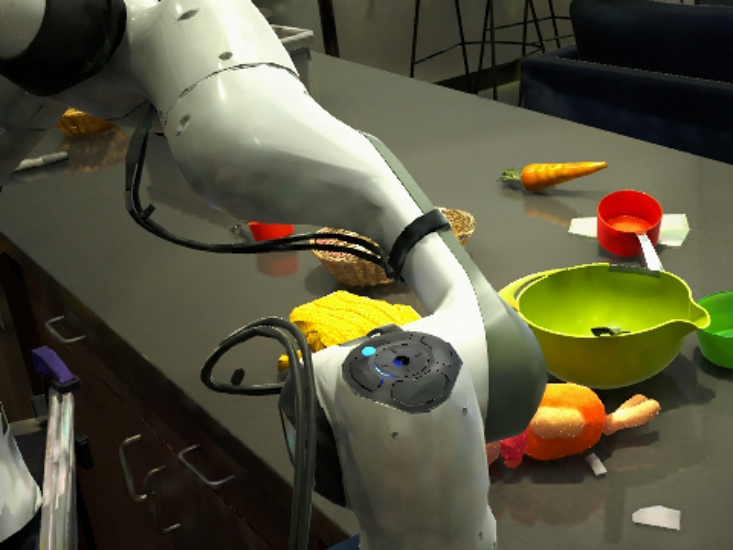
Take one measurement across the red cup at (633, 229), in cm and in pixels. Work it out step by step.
Real size: about 8.2 cm
Opposite edges: (597, 229), (659, 229)
Size in the image = 659 - 597 = 62 px
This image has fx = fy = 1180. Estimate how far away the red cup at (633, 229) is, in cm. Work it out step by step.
Distance from the camera = focal length * real size / size in the image = 1180 * 8.2 / 62 = 156.1 cm
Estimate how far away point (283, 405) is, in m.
0.76
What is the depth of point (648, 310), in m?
1.34
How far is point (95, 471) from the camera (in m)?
1.99
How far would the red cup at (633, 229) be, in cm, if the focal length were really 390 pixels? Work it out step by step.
Distance from the camera = focal length * real size / size in the image = 390 * 8.2 / 62 = 51.6 cm
